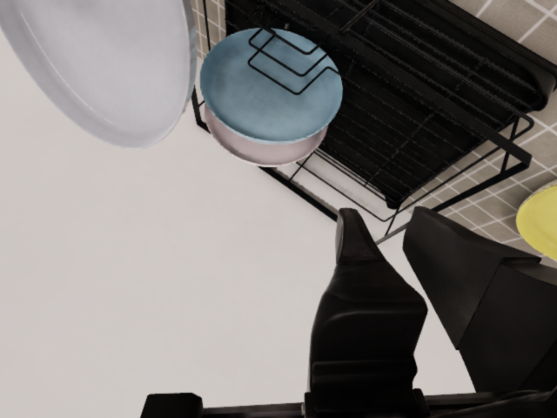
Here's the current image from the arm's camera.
Farther one, the black dish rack at pixel (x=335, y=30) or the point at (x=78, y=352)?
point at (x=78, y=352)

What's nearer the camera in this picture, the point at (x=130, y=250) or the point at (x=431, y=85)?
point at (x=431, y=85)

depth from camera for the point at (x=471, y=373)
Answer in m. Leave out the unit.
0.086

